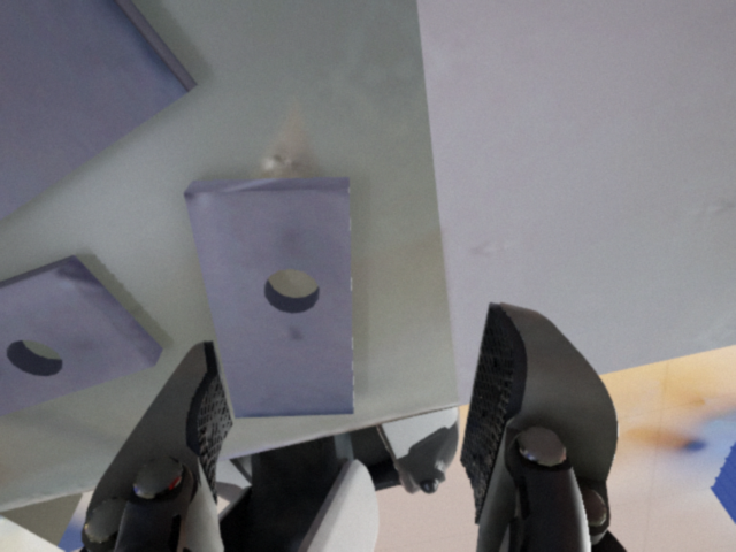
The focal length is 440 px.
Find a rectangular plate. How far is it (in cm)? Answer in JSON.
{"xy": [259, 225], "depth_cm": 13.5}
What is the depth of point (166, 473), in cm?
7.7
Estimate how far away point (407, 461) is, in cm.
90.6
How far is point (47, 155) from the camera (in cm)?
12.0
